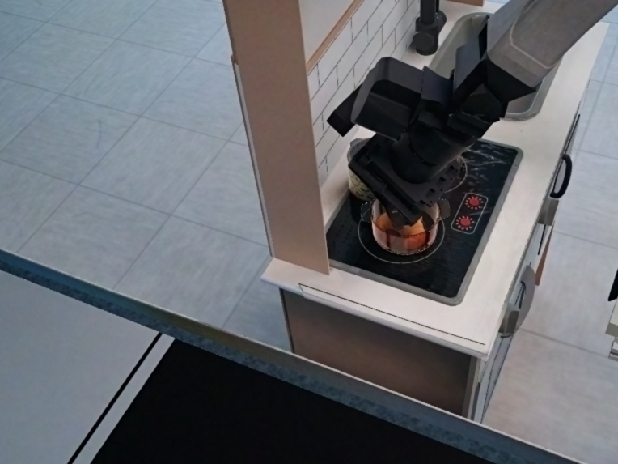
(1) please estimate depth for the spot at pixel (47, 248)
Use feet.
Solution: Estimated at 6.2 feet.
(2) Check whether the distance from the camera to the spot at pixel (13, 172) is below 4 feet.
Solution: No
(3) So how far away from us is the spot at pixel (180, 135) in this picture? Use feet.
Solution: Depth: 7.0 feet.
